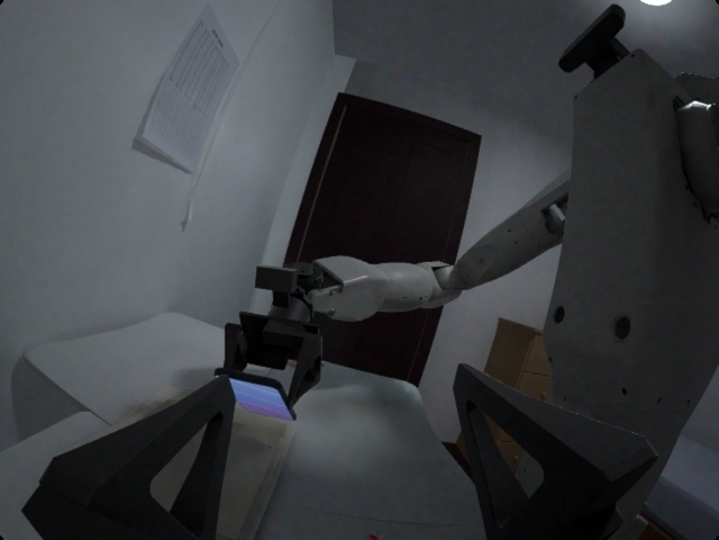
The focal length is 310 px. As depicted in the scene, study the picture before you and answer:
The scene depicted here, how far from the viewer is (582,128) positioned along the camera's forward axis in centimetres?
36.0

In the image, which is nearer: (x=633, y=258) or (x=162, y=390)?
(x=633, y=258)

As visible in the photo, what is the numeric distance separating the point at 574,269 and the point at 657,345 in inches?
6.33

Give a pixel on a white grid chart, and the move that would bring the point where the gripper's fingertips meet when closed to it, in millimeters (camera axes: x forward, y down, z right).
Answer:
(172, 106), offset (457, -434, -440)

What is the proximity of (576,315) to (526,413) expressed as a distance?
0.346 m

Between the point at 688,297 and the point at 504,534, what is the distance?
375 millimetres

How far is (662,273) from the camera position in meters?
0.207

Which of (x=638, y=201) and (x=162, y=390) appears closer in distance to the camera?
(x=638, y=201)

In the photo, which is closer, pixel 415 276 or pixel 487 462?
pixel 487 462

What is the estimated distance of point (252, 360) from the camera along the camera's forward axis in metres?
0.367

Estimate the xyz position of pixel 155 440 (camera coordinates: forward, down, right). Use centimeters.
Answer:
(5.6, 4.2, -5.0)

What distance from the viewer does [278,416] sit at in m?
0.348

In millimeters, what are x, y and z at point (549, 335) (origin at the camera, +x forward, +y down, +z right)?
(363, 91, 263)

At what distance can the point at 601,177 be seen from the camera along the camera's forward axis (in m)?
0.311

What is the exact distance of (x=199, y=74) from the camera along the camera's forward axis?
2.037 feet

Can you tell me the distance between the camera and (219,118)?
2.653 feet

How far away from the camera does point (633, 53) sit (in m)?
0.225

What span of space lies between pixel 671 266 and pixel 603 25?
367 millimetres

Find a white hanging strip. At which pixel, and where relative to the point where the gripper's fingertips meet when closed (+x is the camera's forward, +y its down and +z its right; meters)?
(205, 161), offset (0.709, -0.376, -0.466)
